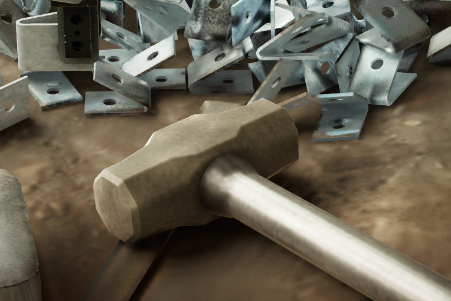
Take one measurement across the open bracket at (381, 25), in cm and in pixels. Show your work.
True span ≈ 4.1 cm
Edges: (354, 39), (412, 10)
Span in the image = √((412 - 354)² + (39 - 10)²) = 65 px
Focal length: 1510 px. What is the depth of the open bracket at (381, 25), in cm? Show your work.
Depth = focal length · true span / span in the image = 1510 · 4.1 / 65 = 95.2 cm
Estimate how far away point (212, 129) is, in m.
0.835
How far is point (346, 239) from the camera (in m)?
0.742
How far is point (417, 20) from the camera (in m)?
0.938
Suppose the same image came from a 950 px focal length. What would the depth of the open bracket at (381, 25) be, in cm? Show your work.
Depth = focal length · true span / span in the image = 950 · 4.1 / 65 = 59.9 cm
